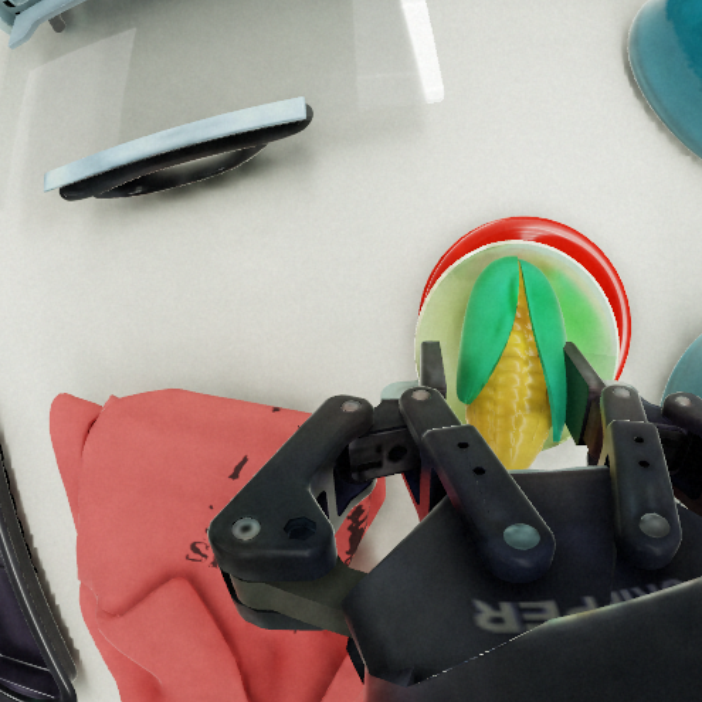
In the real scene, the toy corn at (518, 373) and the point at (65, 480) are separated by 0.213 meters, point to point.
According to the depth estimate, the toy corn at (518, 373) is 0.146 meters from the camera.
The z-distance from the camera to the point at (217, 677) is 0.160 meters.
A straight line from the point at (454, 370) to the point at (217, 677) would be 0.169 meters long.
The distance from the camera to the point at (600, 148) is 0.196 meters.
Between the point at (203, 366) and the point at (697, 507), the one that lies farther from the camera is the point at (203, 366).
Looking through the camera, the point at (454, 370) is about 0.197 meters away.
